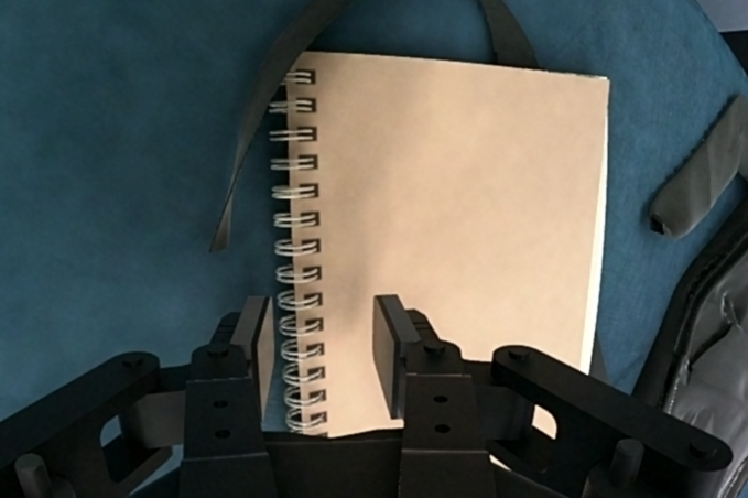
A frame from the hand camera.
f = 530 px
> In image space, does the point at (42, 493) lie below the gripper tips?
Yes.
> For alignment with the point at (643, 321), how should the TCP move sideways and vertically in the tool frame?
Shift 19 centimetres to the right and 5 centimetres down.
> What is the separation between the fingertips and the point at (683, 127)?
I'd put it at 26 centimetres.
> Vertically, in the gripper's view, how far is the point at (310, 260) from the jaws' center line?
It's 2 centimetres up.
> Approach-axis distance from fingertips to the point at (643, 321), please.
The point at (643, 321): 11 centimetres.
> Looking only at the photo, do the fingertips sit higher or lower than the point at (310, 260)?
The fingertips are lower in the photo.
